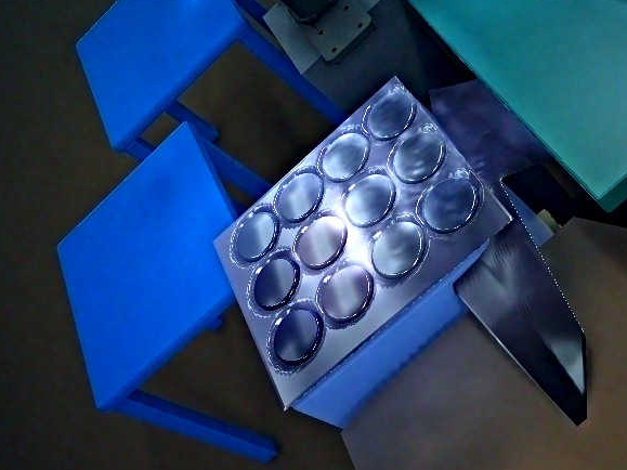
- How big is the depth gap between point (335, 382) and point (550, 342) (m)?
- about 0.12 meters
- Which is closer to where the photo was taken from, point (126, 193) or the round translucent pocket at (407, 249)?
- the round translucent pocket at (407, 249)
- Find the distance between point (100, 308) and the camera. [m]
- about 1.55 meters
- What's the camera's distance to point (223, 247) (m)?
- about 1.03 meters
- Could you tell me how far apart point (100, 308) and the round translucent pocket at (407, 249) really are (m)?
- about 0.84 meters
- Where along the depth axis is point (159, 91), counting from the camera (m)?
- about 1.72 meters
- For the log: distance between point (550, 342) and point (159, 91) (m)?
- about 1.16 meters
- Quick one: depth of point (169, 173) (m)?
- about 1.59 meters
